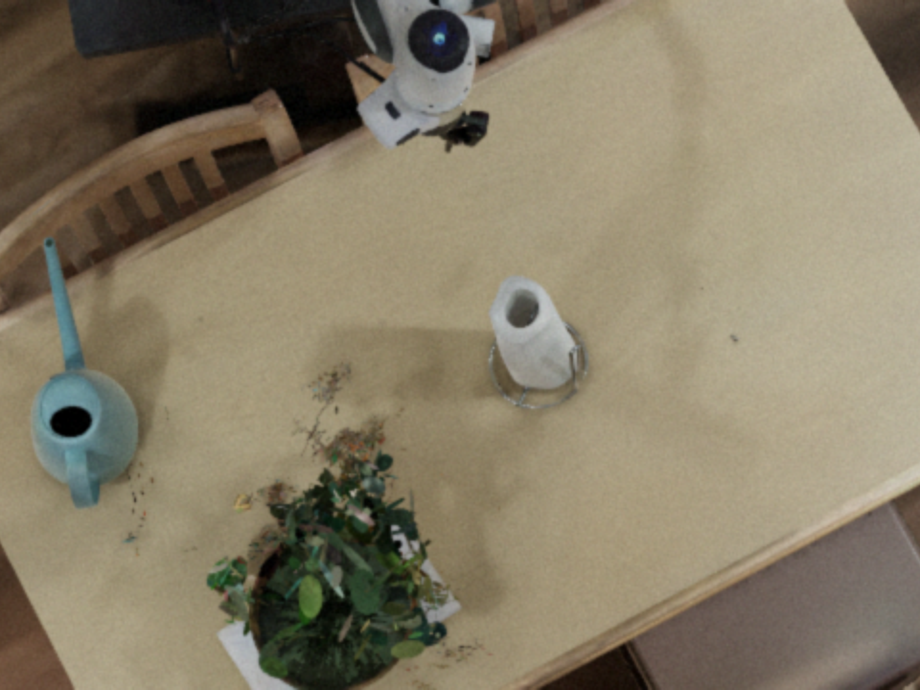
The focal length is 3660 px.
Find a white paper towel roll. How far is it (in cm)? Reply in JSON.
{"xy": [543, 340], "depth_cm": 448.5}
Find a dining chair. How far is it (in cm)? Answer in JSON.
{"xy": [255, 115], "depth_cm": 468.8}
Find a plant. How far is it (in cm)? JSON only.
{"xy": [351, 589], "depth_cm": 447.0}
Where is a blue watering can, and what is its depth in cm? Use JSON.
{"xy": [83, 424], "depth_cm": 471.0}
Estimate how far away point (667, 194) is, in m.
4.767
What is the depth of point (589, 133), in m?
4.785
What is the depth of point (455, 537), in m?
4.680
